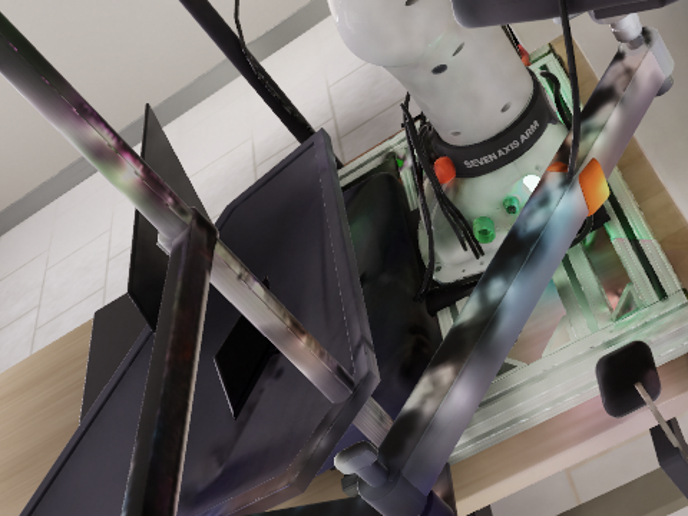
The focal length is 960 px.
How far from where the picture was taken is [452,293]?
104.0cm

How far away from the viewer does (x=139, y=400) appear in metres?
1.067

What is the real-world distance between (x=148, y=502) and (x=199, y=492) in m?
0.346

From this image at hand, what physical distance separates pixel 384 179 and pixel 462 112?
294 millimetres

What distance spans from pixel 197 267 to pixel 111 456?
1.308ft

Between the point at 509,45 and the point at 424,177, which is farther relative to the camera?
the point at 424,177

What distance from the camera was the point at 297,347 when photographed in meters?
0.827

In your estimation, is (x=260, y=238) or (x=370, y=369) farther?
(x=260, y=238)

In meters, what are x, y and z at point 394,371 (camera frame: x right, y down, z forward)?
(0.052, 0.115, 0.969)

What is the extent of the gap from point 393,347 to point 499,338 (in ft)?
1.855

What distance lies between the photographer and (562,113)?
0.999 m

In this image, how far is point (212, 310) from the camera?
3.602 feet

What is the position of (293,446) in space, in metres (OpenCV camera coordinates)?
(-0.047, 0.173, 0.881)

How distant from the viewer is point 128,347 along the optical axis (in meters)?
1.399

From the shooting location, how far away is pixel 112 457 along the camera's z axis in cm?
102.8

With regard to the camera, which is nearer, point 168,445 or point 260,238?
point 168,445

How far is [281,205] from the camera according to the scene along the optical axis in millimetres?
1156

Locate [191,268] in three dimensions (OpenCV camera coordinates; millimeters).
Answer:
(-113, 8, 712)

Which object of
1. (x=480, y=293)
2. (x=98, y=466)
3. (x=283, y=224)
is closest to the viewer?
(x=480, y=293)

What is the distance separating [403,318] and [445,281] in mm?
70

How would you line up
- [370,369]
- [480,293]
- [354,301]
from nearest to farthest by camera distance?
[480,293], [370,369], [354,301]

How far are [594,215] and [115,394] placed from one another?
0.569 m

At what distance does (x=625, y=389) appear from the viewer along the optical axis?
0.836 meters
